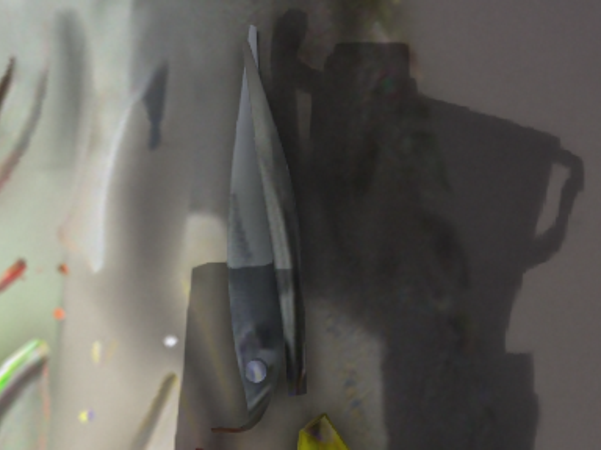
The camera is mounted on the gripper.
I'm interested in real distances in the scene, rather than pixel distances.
Pixel (254, 417) lies at a distance from pixel (295, 371) of about 0.9 inches.
Straight-line distance, pixel (254, 189) to pixel (248, 267): 1.3 inches.
The distance from the camera to pixel (248, 267) is 7.2 inches.
The estimated depth of pixel (249, 355) from the camera is 6.9 inches.
From the lens, pixel (260, 238) is about 7.4 inches away.
A straight line from pixel (249, 355) to pixel (241, 257) would be 1.5 inches long.
From where the picture was taken, pixel (254, 189) is about 7.5 inches away.
